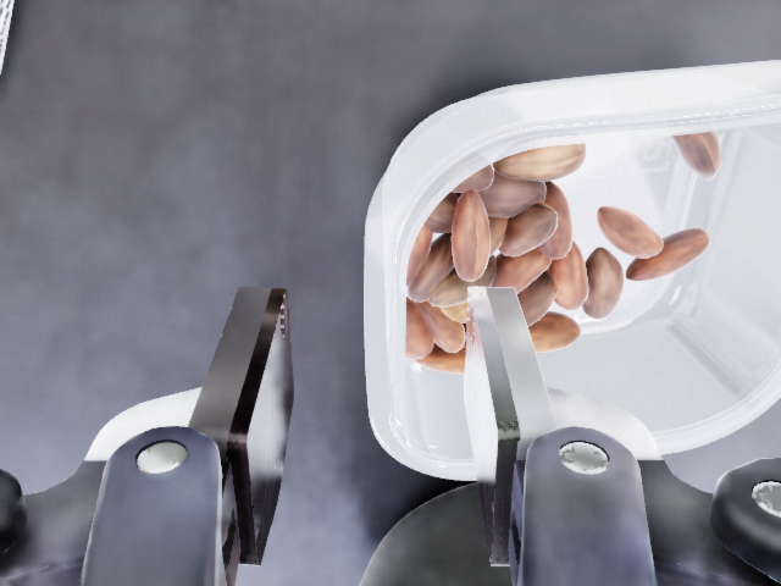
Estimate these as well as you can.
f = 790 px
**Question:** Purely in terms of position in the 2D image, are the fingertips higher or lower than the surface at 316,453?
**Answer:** Higher

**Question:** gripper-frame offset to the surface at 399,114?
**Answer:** 4 millimetres right; 27 millimetres up; 36 millimetres forward

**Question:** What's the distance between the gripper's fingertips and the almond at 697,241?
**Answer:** ~78 millimetres

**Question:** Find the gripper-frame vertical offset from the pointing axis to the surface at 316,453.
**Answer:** 65 millimetres down

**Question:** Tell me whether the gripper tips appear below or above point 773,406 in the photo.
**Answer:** Above

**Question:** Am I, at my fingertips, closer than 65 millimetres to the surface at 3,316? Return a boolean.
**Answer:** False

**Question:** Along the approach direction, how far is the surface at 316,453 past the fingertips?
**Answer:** ~50 millimetres

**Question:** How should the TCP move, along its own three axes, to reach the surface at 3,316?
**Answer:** 78 millimetres left; 14 millimetres down; 31 millimetres forward

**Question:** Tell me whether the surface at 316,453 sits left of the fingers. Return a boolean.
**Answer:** True

